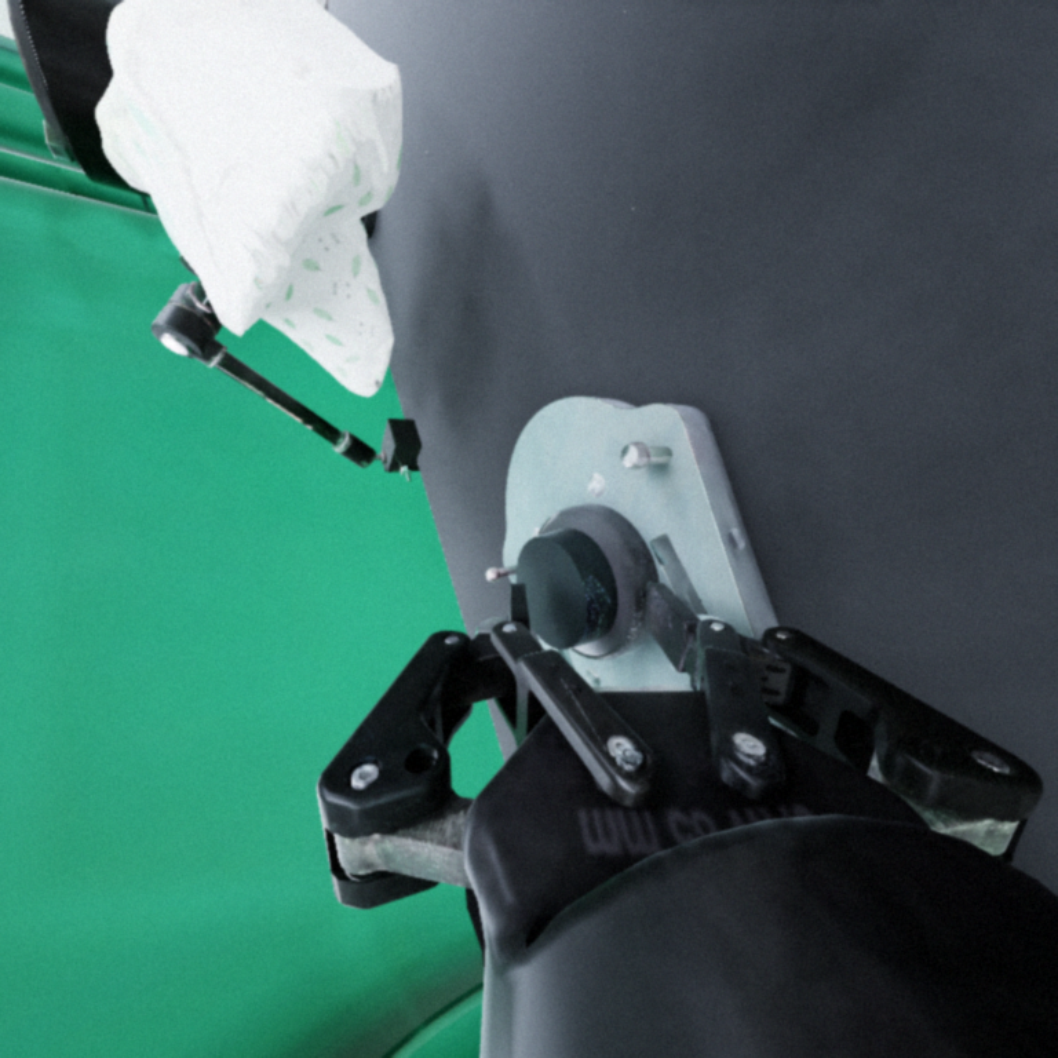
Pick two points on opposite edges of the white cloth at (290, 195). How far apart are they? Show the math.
Real size ≈ 15.7 cm
Endpoints: (137, 189), (386, 200)
Size in pixels = √((386 − 137)² + (200 − 189)²) = 249 px
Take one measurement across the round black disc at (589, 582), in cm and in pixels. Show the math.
Real size ≈ 8.3 cm
Endpoints: (566, 508), (613, 658)
Size in pixels = √((613 − 566)² + (658 − 508)²) = 157 px
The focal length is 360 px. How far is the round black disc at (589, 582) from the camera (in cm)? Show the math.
Distance from the camera = focal length × real size / size in pixels = 360 × 8.3 / 157 = 19.0 cm
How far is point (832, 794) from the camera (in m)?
0.067
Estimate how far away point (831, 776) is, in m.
0.071
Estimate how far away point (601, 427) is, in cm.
19.5
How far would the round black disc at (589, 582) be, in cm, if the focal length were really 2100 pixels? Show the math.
Distance from the camera = focal length × real size / size in pixels = 2100 × 8.3 / 157 = 111.0 cm
